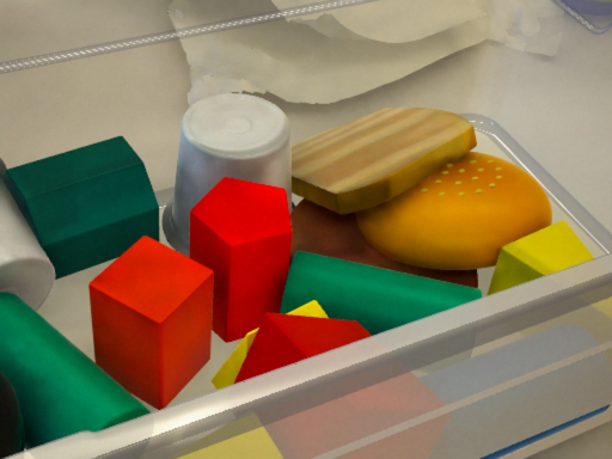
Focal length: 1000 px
Depth-wise, the red block located at (140,300) or the toy toast located at (395,147): which comes first? Tell me briefly. The closer one is the red block.
Depth-wise, the dark green block located at (95,197) or the spot at (36,359): which comes first? Tell me briefly. The closer one is the spot at (36,359).
Depth-wise, the spot at (172,301) or the spot at (458,188): which comes first? Tell me briefly. The closer one is the spot at (172,301).
